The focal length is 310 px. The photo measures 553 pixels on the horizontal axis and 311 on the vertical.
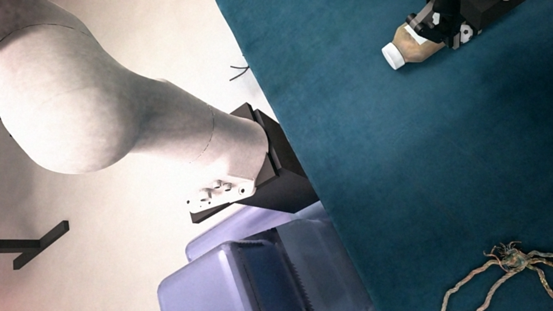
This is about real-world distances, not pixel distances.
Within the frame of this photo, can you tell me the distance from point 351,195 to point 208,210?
0.915ft

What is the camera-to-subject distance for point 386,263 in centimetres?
45.4

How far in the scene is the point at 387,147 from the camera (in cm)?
49.2

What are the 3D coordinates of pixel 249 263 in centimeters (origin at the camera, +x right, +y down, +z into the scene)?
(-5.0, 19.6, 56.7)

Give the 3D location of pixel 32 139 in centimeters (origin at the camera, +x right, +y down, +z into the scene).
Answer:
(-19.2, -1.2, 24.6)

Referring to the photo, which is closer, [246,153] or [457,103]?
[457,103]

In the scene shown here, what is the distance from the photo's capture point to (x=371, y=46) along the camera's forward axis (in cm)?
54.6

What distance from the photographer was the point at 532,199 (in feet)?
1.288

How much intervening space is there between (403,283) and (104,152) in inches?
16.14

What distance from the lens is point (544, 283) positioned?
1.198 feet

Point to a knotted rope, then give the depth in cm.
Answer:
(513, 253), 37.6 cm

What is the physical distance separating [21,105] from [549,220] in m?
0.560

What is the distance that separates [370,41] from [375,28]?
0.026 meters

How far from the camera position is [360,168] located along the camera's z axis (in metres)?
0.504

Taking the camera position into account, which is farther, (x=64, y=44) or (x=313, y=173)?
(x=313, y=173)

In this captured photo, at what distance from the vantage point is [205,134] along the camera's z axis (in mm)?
457

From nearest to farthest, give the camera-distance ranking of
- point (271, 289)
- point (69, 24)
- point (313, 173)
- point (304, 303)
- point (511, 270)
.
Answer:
point (69, 24) → point (511, 270) → point (313, 173) → point (271, 289) → point (304, 303)

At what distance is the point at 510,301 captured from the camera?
0.379 m
